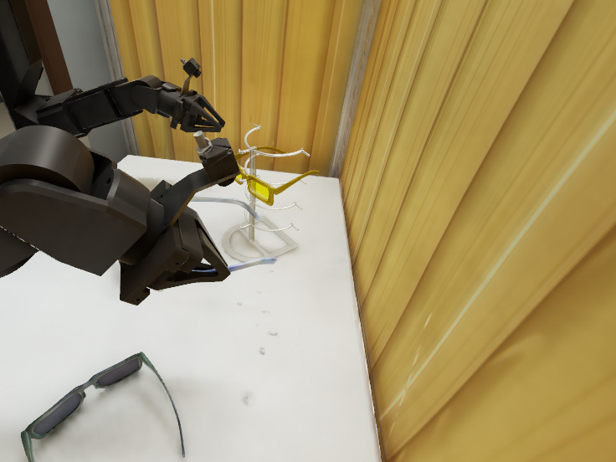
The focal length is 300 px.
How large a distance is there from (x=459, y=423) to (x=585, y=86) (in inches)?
10.03

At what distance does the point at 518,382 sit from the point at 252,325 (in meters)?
0.371

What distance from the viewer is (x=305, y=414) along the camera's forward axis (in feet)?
1.364

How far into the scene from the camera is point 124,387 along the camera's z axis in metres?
0.388

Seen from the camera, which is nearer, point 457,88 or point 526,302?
point 526,302

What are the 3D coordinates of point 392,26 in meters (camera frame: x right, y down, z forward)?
(0.152, -0.394, 0.600)

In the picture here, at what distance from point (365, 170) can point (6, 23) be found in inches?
29.64

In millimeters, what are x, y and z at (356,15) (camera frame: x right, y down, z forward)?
(111, -543, 769)

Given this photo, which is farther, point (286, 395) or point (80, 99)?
point (80, 99)

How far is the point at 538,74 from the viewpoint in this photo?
0.772ft

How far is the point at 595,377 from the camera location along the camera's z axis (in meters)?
0.178

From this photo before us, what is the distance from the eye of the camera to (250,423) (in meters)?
0.392

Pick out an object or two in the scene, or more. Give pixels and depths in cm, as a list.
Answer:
- green framed sunglasses [34, 428]: 30.5 cm
- display rack [251, 224]: 63.2 cm
- yellow glasses [262, 192]: 53.1 cm

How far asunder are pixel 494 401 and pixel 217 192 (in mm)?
729

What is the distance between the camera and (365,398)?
1.477 ft

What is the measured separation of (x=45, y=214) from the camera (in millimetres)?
155

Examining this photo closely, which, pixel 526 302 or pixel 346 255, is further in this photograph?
pixel 346 255

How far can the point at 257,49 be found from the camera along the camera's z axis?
0.804m
